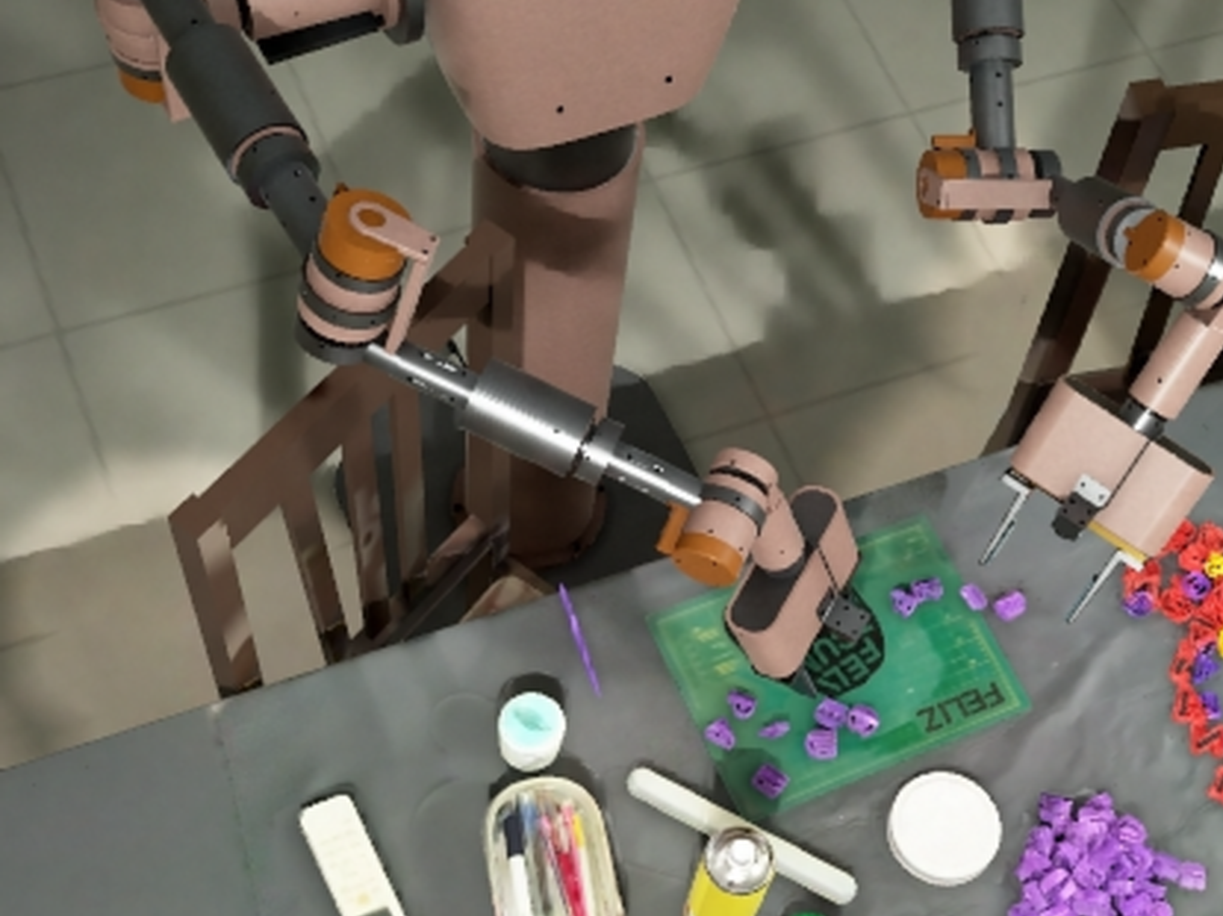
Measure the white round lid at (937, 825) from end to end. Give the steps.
Real size ≈ 10.0 cm
Edges: (893, 803), (993, 853)
Size in the image = √((993 - 893)² + (853 - 803)²) = 112 px
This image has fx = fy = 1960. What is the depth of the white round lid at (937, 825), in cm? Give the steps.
Depth = focal length · real size / size in the image = 1960 · 10.0 / 112 = 175.0 cm
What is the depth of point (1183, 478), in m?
1.566
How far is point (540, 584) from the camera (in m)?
2.171
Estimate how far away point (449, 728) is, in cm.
175.1
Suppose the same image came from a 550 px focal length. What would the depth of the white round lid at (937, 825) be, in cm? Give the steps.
Depth = focal length · real size / size in the image = 550 · 10.0 / 112 = 49.1 cm
